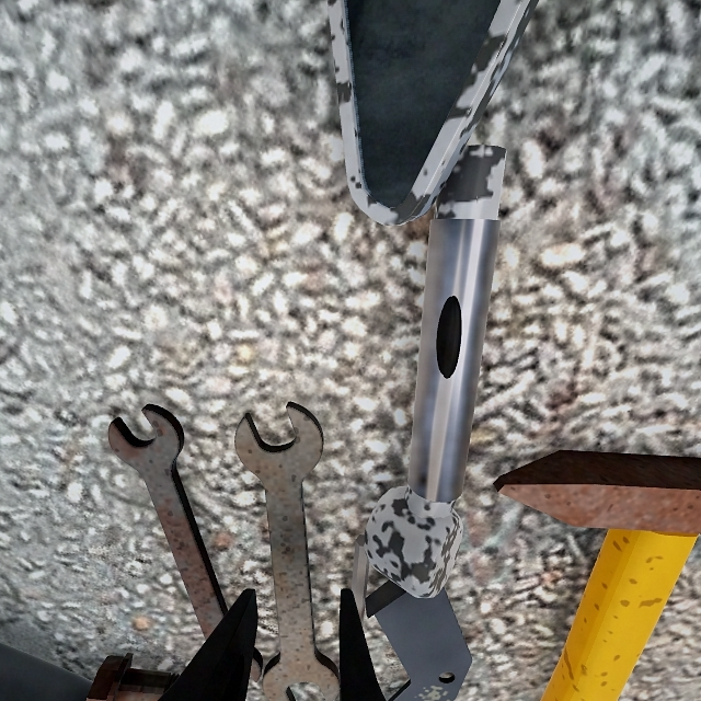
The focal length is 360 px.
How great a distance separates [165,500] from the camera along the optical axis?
11.5 centimetres

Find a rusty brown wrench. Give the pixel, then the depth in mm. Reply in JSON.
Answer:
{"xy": [198, 579], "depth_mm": 125}

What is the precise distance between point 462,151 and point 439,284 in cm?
2.7

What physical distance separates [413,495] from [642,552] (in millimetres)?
73

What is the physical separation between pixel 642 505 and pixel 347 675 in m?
0.09

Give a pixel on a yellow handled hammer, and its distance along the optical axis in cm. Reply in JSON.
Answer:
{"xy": [622, 600], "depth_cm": 11.4}

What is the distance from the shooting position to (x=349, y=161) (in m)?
0.08

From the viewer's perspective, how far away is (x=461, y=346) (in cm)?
8.4

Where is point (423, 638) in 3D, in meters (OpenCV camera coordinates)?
(0.027, 0.106, 0.133)

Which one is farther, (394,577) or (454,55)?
(394,577)

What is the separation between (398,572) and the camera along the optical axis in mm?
97

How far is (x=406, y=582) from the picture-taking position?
3.77 inches

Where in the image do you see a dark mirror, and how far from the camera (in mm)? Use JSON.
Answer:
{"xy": [423, 91], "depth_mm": 67}

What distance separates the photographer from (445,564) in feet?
0.33

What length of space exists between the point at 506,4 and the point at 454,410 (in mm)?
75

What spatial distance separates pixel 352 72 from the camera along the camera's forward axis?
0.247 ft

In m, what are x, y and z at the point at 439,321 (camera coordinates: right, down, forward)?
(0.021, -0.007, 0.084)

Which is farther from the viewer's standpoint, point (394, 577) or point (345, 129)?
point (394, 577)

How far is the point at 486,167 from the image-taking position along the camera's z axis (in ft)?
0.24

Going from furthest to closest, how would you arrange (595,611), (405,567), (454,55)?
(595,611) → (405,567) → (454,55)
